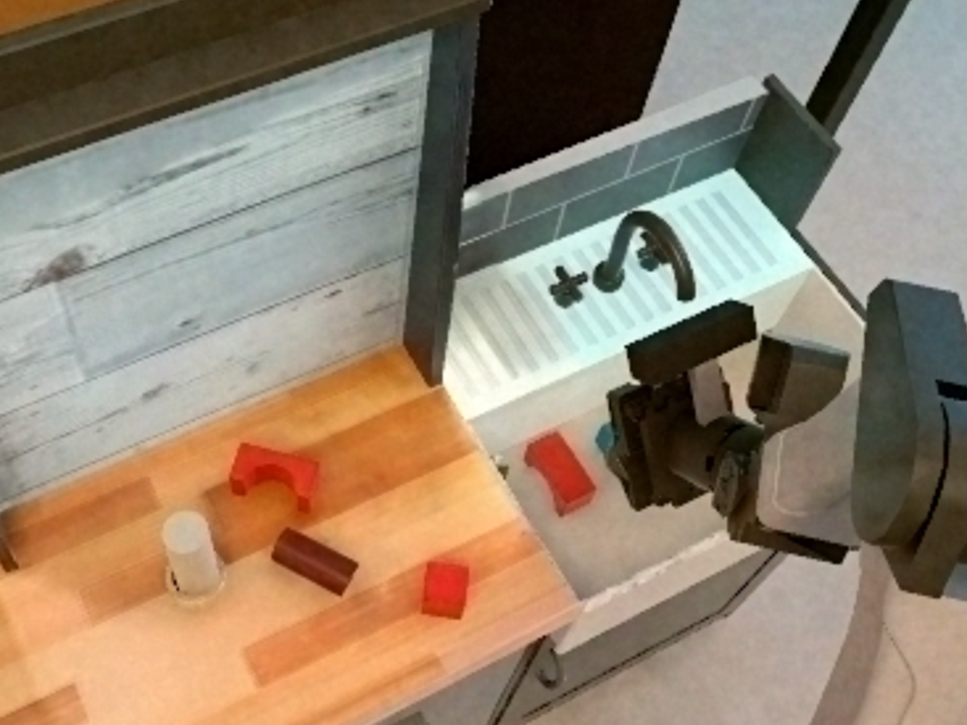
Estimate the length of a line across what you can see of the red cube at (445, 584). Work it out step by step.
Real size: about 3.6 cm
Endpoints: (441, 616), (448, 564)
Size in the image = sqrt((448 - 441)^2 + (616 - 564)^2) = 52 px
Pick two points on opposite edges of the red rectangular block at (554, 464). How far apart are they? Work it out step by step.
Real size: about 6.5 cm
Endpoints: (539, 440), (582, 508)
Size in the image = sqrt((582 - 539)^2 + (508 - 440)^2) = 80 px
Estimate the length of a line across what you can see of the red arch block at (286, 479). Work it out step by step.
Real size: about 6.3 cm
Endpoints: (232, 466), (318, 488)
Size in the image = sqrt((318 - 232)^2 + (488 - 466)^2) = 89 px
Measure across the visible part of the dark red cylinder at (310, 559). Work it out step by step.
Real size: about 5.7 cm
Endpoints: (276, 543), (350, 579)
Size in the image = sqrt((350 - 276)^2 + (579 - 543)^2) = 82 px
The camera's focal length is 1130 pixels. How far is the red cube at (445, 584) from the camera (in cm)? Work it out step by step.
Depth = focal length * real size / size in the image = 1130 * 3.6 / 52 = 78.2 cm
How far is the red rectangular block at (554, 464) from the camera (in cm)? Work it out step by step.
Depth = focal length * real size / size in the image = 1130 * 6.5 / 80 = 91.8 cm
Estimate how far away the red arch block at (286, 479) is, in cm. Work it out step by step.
Depth = focal length * real size / size in the image = 1130 * 6.3 / 89 = 80.0 cm
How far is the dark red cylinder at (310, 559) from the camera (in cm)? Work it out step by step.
Depth = focal length * real size / size in the image = 1130 * 5.7 / 82 = 78.5 cm
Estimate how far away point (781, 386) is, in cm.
71.3
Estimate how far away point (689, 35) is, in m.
1.85
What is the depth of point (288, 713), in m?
0.74
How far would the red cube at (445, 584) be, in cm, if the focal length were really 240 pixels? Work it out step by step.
Depth = focal length * real size / size in the image = 240 * 3.6 / 52 = 16.6 cm
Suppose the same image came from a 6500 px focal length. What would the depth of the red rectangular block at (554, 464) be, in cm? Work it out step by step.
Depth = focal length * real size / size in the image = 6500 * 6.5 / 80 = 528.1 cm
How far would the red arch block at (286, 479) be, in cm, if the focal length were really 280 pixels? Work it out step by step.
Depth = focal length * real size / size in the image = 280 * 6.3 / 89 = 19.8 cm
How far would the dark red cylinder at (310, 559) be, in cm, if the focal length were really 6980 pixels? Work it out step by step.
Depth = focal length * real size / size in the image = 6980 * 5.7 / 82 = 485.2 cm
